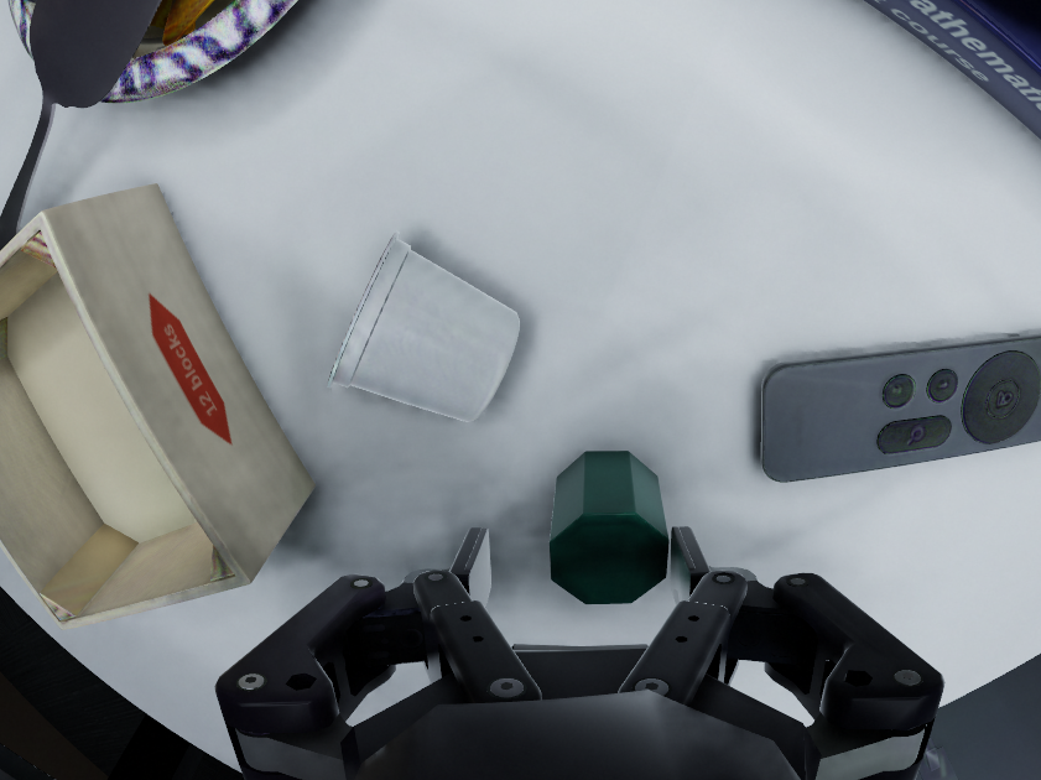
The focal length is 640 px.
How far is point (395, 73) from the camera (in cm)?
18.0
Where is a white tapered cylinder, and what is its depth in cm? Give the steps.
Position in the image: (426, 318)
Opposite edges: (357, 307), (505, 372)
Span in pixels = √((505 − 357)² + (372 − 307)²) = 162 px
True span ≈ 4.4 cm
Distance from the camera = focal length × true span ÷ span in pixels = 640 × 4.4 ÷ 162 = 17.4 cm
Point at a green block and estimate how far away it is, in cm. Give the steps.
Position in the image: (599, 487)
Opposite edges: (609, 450), (609, 604)
Span in pixels = 604 − 450 = 154 px
True span ≈ 5.3 cm
Distance from the camera = focal length × true span ÷ span in pixels = 640 × 5.3 ÷ 154 = 22.0 cm
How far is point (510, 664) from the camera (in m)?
0.109
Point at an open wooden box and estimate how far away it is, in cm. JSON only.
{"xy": [178, 448], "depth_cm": 16.6}
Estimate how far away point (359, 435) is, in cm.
22.5
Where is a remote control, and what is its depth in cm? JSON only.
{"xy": [1008, 374], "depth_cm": 20.3}
